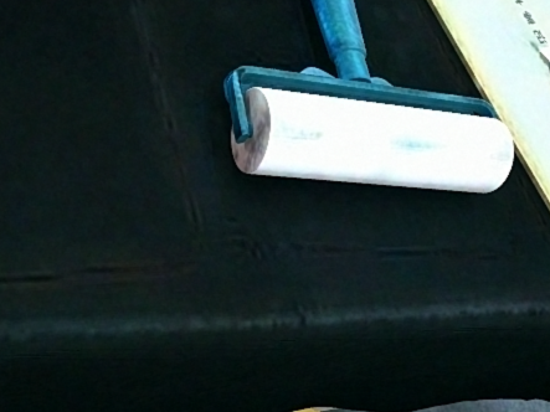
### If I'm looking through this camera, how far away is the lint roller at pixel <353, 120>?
Roughly 0.465 metres

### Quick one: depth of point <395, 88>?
Roughly 0.510 metres

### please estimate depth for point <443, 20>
Roughly 0.602 metres

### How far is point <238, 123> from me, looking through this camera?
Roughly 0.448 metres

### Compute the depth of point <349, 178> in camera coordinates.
Roughly 0.479 metres

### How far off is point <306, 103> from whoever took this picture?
Roughly 0.456 metres

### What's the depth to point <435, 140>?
Roughly 0.489 metres

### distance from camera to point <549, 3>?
Roughly 0.667 metres

